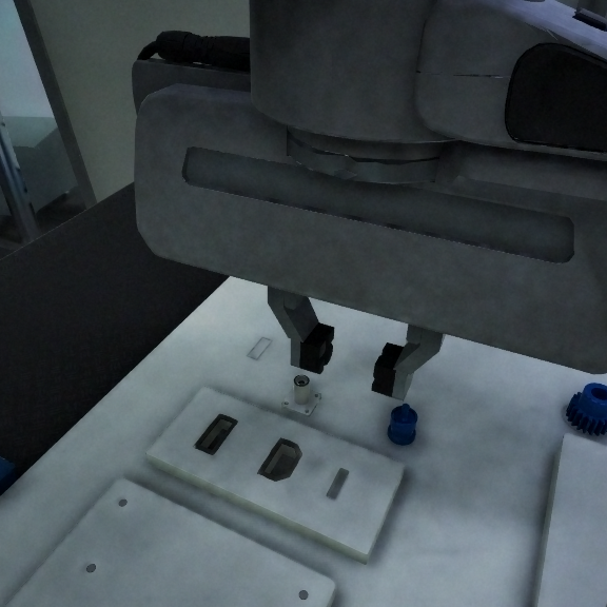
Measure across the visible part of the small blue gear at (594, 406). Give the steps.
True size ≈ 2.6 cm
Endpoints: (582, 430), (605, 385)
Size in pixels = √((605 − 582)² + (430 − 385)²) = 51 px
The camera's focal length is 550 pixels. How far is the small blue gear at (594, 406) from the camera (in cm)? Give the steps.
Depth = focal length × true size / size in pixels = 550 × 2.6 / 51 = 28.0 cm
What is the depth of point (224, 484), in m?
0.254
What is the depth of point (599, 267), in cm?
16.8
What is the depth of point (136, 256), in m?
0.435
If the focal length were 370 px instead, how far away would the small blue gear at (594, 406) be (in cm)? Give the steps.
Depth = focal length × true size / size in pixels = 370 × 2.6 / 51 = 18.9 cm
